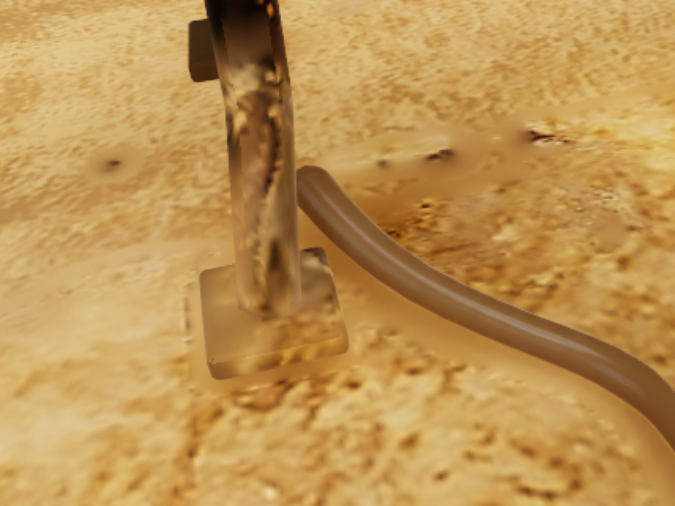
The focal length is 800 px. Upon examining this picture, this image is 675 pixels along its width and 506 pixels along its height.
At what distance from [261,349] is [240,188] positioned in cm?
5.1

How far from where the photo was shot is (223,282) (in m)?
0.274

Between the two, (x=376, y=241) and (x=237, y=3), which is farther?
(x=376, y=241)

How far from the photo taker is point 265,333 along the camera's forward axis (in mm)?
254

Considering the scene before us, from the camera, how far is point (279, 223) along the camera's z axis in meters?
0.250

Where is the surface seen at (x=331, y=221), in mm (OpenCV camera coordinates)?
(-2, -10, 262)

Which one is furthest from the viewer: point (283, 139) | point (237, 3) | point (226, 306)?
point (226, 306)

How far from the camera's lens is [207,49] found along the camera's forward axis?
392mm

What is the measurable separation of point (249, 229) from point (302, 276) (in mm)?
31

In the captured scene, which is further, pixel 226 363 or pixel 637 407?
pixel 226 363

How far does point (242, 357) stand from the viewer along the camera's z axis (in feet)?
0.819

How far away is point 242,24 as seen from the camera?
226 millimetres

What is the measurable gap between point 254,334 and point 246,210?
4.0 centimetres

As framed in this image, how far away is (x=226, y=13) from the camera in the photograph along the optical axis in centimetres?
22.5

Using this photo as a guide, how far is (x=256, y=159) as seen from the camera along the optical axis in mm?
243

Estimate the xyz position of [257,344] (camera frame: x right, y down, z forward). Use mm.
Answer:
(-25, 29, 251)

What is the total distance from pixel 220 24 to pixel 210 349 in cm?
9.9

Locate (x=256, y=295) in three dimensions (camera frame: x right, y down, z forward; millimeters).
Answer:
(-26, 14, 255)

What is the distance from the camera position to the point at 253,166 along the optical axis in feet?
0.798

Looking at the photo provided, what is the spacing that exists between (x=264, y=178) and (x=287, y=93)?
0.027m

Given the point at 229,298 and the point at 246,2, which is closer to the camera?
the point at 246,2

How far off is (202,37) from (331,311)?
202 millimetres

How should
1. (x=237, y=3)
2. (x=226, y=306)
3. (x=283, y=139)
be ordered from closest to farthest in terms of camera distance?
(x=237, y=3) < (x=283, y=139) < (x=226, y=306)
